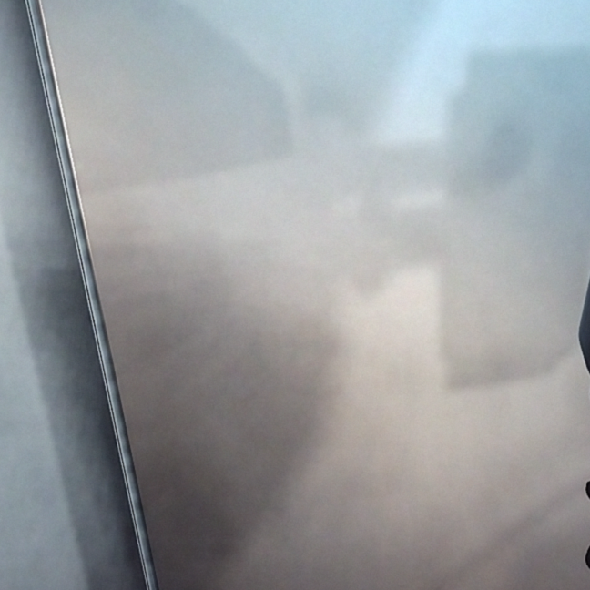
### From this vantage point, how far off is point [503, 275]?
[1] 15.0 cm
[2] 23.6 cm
1

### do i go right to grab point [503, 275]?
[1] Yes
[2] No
1

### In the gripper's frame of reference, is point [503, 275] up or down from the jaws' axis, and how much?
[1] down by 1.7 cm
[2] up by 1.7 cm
1

